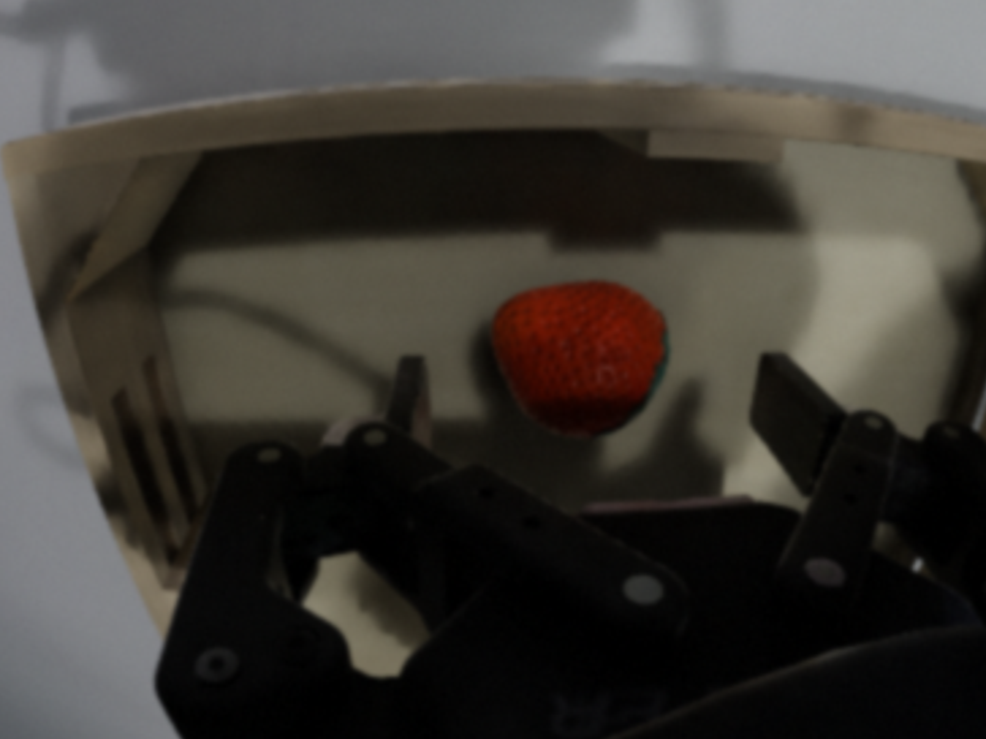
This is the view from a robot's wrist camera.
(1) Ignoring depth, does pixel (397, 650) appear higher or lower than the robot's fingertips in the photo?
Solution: lower
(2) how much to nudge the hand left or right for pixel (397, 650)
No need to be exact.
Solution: left by 6 cm
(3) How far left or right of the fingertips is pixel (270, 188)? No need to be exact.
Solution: left by 9 cm
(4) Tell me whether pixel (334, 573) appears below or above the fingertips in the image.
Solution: below
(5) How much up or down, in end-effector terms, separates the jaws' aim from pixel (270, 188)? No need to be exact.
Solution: up by 5 cm
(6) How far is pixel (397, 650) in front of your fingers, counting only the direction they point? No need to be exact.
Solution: 2 cm
